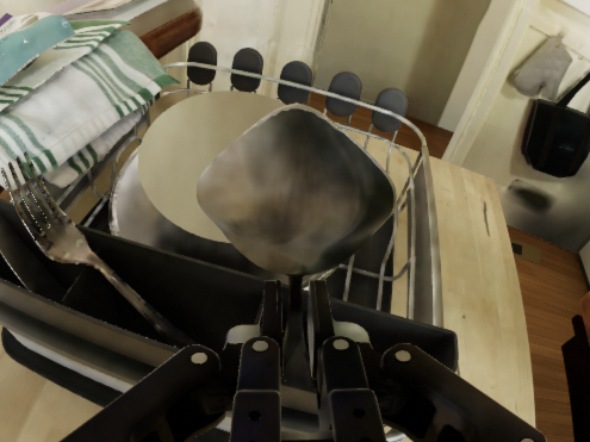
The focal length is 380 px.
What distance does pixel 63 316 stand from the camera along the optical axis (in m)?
0.151

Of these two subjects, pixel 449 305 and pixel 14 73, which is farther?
pixel 449 305

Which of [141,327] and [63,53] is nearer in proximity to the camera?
[141,327]

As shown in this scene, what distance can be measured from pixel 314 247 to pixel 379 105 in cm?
36.1

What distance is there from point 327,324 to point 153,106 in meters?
0.546

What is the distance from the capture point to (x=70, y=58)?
0.933 feet

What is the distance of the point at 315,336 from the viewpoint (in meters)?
0.119

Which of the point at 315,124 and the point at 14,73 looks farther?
the point at 14,73

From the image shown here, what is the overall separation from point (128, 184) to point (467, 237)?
1.380 feet

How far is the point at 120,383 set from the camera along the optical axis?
19.9 cm

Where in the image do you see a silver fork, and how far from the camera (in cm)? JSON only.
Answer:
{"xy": [53, 236], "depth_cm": 17.2}

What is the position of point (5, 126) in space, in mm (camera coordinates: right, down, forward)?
(-222, -78, 225)

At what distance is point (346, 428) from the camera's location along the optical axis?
77 millimetres

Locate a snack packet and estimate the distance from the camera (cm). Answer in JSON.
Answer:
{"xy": [7, 48], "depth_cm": 21.8}

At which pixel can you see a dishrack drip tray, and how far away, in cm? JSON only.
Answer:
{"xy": [84, 390], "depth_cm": 21.0}

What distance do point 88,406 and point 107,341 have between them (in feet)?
0.484

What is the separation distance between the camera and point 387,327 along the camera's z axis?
188 millimetres

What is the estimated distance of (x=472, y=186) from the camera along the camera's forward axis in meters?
0.568

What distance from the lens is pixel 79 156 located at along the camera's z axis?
0.280 meters

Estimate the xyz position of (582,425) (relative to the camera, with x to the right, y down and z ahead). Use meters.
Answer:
(0.431, 0.290, 0.382)
